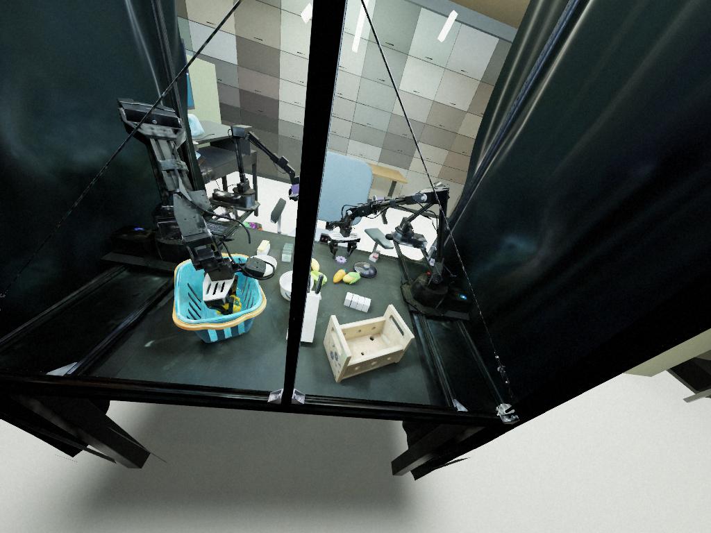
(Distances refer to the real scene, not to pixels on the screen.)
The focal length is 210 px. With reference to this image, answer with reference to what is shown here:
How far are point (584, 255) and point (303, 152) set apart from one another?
25.54 inches

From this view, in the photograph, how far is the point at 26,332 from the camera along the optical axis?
1.540ft

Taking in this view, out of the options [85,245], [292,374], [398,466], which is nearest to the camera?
[292,374]

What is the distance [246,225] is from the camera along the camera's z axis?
133.1 cm

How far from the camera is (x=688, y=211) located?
35.0 centimetres

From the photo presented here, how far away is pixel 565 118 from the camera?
0.594 metres

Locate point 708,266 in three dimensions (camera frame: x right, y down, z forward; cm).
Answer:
(55.3, -0.1, 32.7)

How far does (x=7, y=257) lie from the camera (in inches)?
17.22

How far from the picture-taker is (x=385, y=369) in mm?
611

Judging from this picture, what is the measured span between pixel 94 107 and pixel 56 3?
192mm

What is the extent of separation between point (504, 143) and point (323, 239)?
857 mm

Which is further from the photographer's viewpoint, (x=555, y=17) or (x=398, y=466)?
(x=398, y=466)

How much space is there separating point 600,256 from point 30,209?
124.7cm

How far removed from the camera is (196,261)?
1.464 ft

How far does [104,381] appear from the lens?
1.404 feet

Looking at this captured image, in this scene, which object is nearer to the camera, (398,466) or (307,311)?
(307,311)

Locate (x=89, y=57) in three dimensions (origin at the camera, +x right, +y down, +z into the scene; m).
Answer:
(-0.652, -0.514, 0.512)
